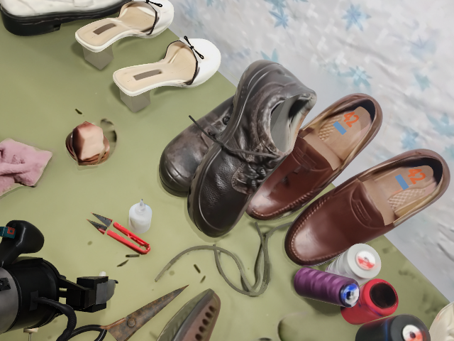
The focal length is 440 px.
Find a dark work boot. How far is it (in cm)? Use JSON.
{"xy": [225, 167], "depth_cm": 66.8}
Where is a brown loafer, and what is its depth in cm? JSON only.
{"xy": [383, 196], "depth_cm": 72.2}
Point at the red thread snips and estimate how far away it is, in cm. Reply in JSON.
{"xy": [113, 234], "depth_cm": 70.5}
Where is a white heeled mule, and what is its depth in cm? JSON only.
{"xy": [137, 12], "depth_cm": 94.6}
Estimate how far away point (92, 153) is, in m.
0.723
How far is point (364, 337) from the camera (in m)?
0.667
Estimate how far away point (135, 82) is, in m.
0.783
